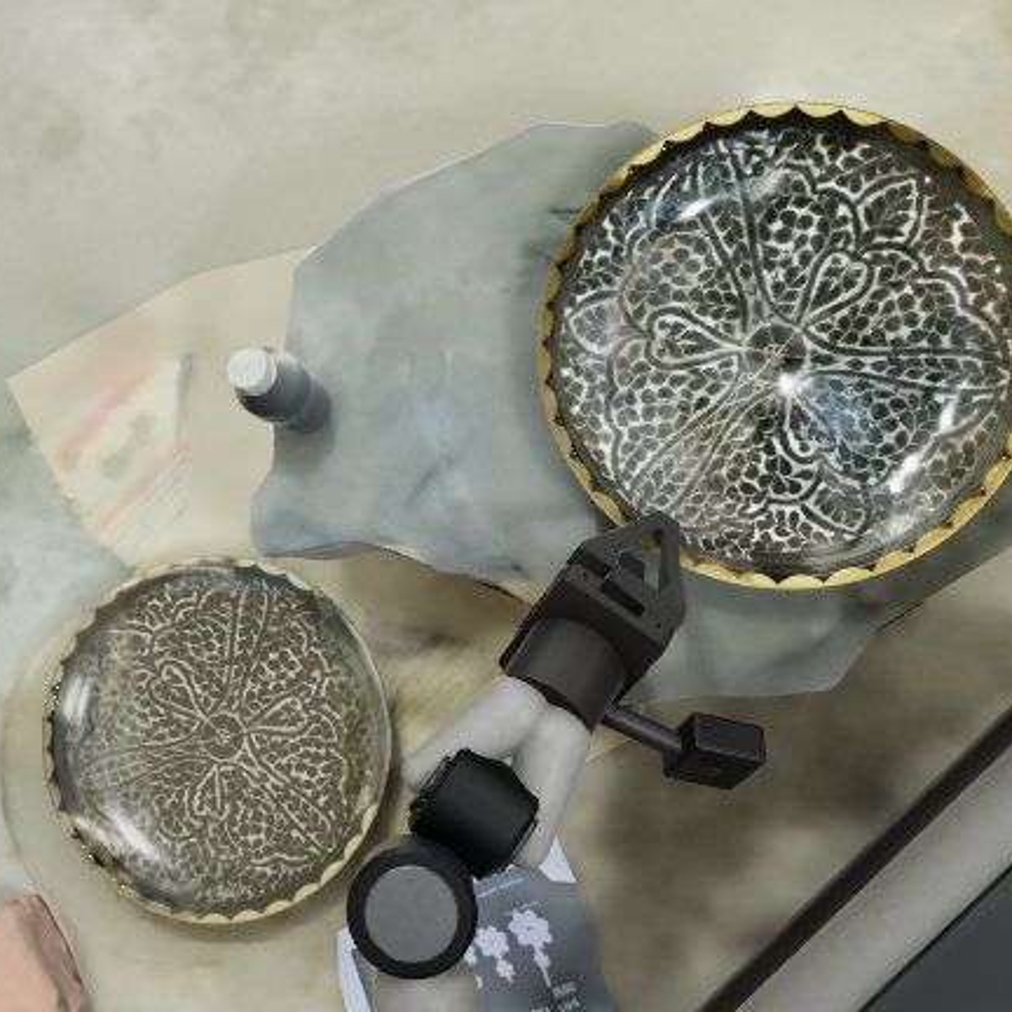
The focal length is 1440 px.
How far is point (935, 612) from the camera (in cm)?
104.8
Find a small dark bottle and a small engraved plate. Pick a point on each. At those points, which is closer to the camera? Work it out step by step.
Small dark bottle: at (303, 413), depth ≈ 90.7 cm
Small engraved plate: at (169, 706), depth ≈ 115.9 cm
Compare the depths: 90.7 < 115.9
Closer to the camera: small dark bottle
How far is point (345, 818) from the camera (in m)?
1.10
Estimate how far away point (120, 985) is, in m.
1.14
